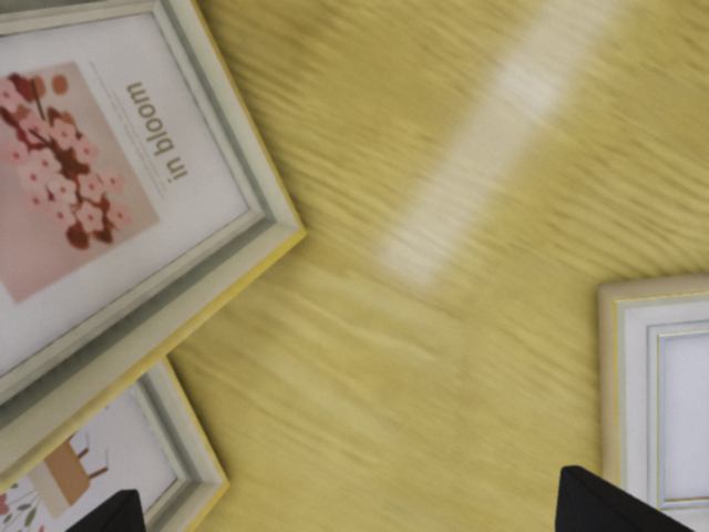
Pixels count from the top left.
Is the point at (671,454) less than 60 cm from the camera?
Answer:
yes
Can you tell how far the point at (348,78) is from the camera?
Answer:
31.2 cm
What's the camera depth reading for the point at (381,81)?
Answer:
31.1 cm
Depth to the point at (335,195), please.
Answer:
32.9 cm
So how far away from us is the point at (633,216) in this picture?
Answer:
32.3 cm
